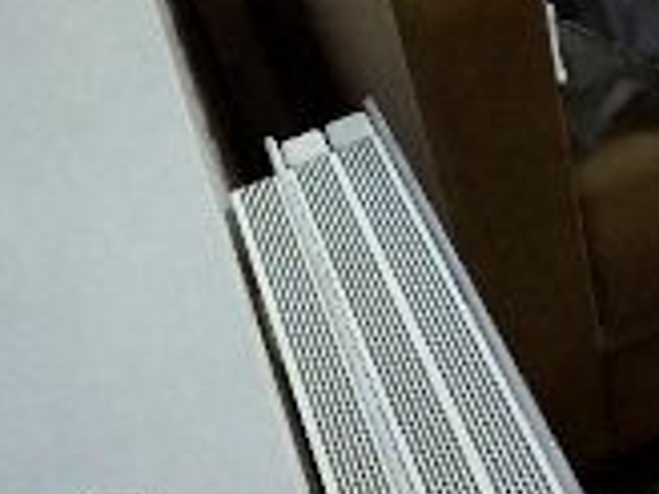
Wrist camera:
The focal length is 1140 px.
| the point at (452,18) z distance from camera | 77.0 cm |
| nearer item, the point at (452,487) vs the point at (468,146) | the point at (452,487) |
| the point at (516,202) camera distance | 89.3 cm |
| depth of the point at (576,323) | 100.2 cm |
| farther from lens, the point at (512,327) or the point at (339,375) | the point at (512,327) |
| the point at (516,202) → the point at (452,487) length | 36.8 cm |
